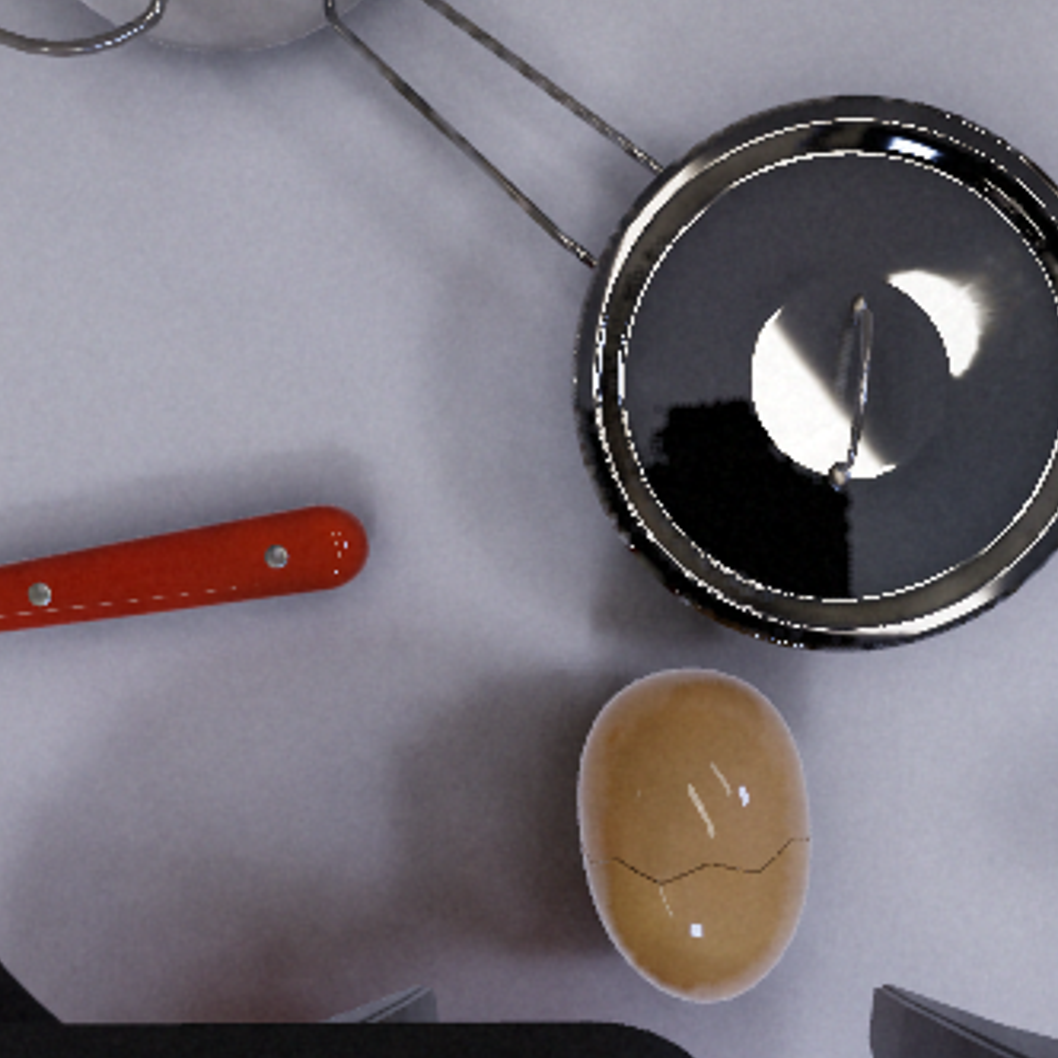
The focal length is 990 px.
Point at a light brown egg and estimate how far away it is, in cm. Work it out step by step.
Location: (702, 913)
Edge pixels: (606, 930), (799, 916)
Apparent size = √((799 - 606)² + (930 - 916)²) = 194 px
Physical size ≈ 3.5 cm
Distance from the camera = focal length · physical size / apparent size = 990 · 3.5 / 194 = 17.9 cm
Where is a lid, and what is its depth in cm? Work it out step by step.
Location: (811, 288)
Edge pixels: (847, 96), (847, 652)
Apparent size = 652 - 96 = 556 px
Physical size ≈ 9.9 cm
Distance from the camera = focal length · physical size / apparent size = 990 · 9.9 / 556 = 17.6 cm
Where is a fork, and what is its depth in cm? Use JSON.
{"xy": [27, 594], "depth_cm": 20.2}
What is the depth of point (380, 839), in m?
0.218
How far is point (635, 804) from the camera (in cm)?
17.2
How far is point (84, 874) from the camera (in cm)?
22.0
